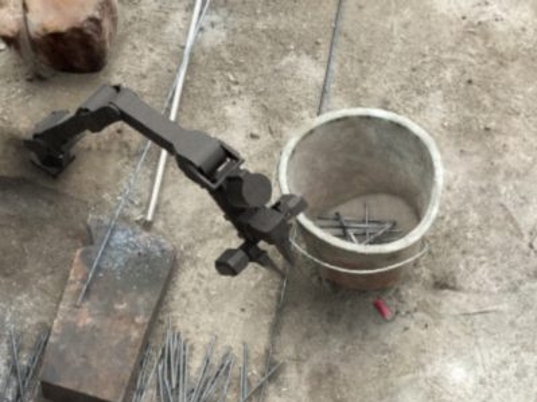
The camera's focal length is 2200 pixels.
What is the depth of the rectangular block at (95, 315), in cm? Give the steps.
Physical size: about 17.0 cm
Edge pixels: (60, 303), (150, 334)
Size in the image = sqrt((150 - 60)^2 + (334 - 303)^2) = 95 px
Distance from the camera = focal length * physical size / size in the image = 2200 * 17.0 / 95 = 393.7 cm
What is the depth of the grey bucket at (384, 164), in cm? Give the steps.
Physical size: about 32.7 cm
Edge pixels: (330, 279), (379, 109)
Size in the image = sqrt((379 - 330)^2 + (279 - 109)^2) = 177 px
Distance from the camera = focal length * physical size / size in the image = 2200 * 32.7 / 177 = 406.4 cm
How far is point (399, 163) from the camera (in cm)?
407.9
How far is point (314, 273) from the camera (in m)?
4.079
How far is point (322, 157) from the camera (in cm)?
402.5
